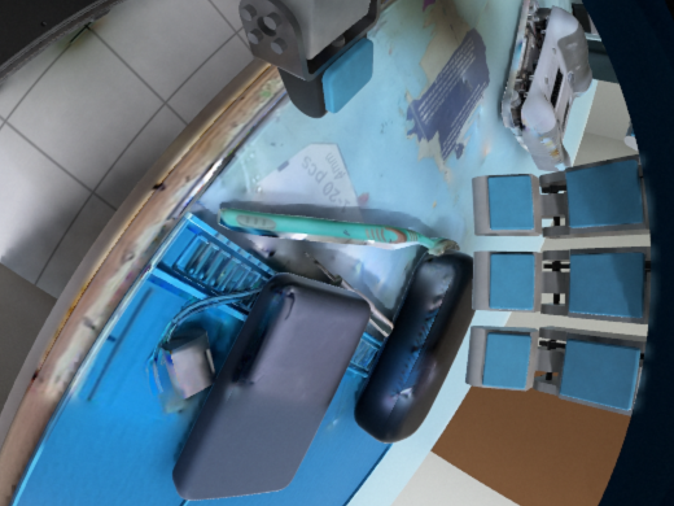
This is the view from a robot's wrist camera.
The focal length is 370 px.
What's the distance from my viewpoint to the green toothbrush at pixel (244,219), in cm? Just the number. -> 14.7
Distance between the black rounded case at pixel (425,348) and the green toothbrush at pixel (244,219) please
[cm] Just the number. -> 14.6
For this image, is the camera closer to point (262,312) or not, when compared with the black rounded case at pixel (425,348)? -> Yep.
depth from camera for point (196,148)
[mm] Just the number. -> 139
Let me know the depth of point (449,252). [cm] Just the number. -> 24.8
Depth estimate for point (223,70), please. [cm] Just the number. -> 94.7
